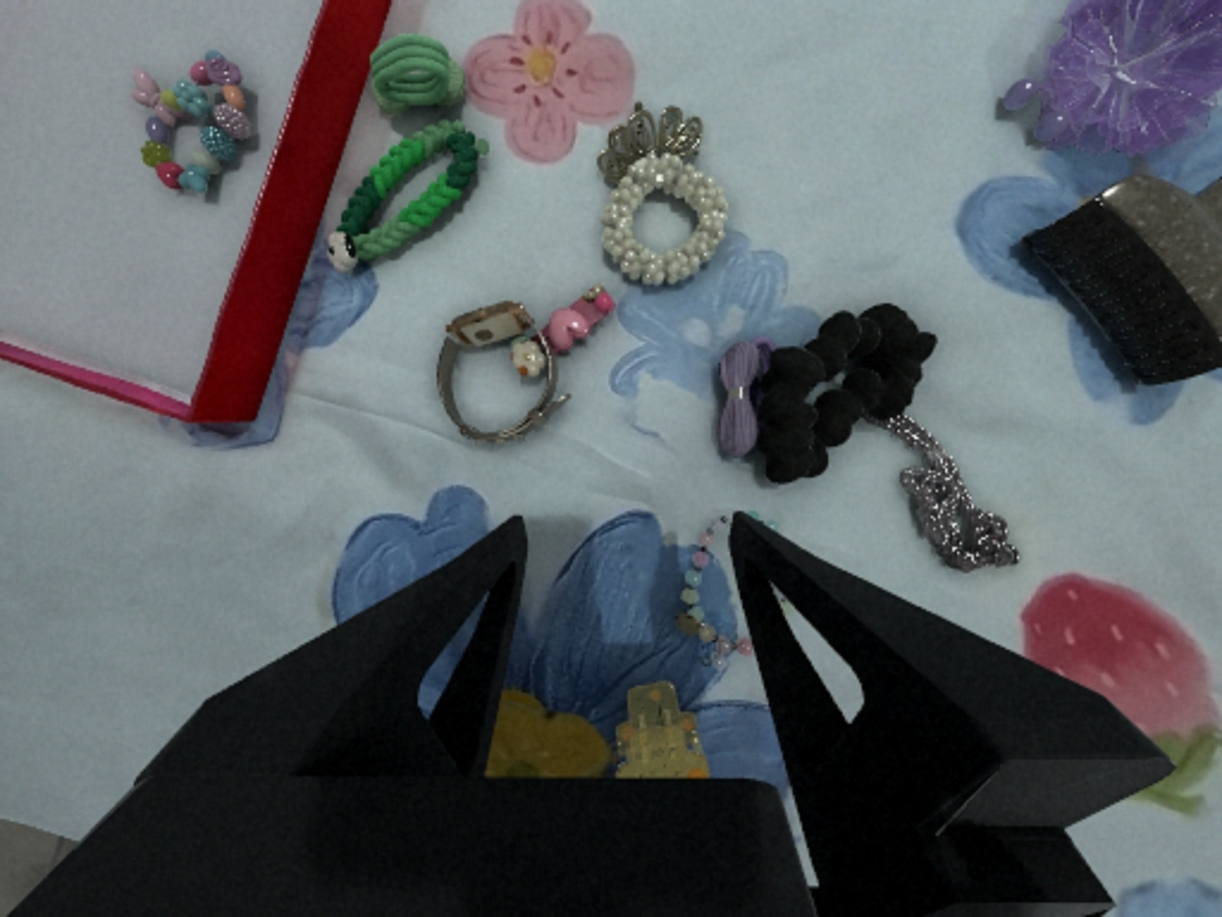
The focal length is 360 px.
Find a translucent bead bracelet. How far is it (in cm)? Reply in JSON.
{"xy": [705, 631], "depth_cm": 17.2}
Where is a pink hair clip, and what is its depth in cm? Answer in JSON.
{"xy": [597, 306], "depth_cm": 17.7}
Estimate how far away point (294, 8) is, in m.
0.186
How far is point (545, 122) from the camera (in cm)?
18.2
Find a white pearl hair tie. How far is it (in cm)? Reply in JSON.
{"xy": [714, 201], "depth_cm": 16.9}
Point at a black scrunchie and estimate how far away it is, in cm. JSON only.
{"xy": [877, 335], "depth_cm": 15.3}
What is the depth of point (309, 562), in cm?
17.8
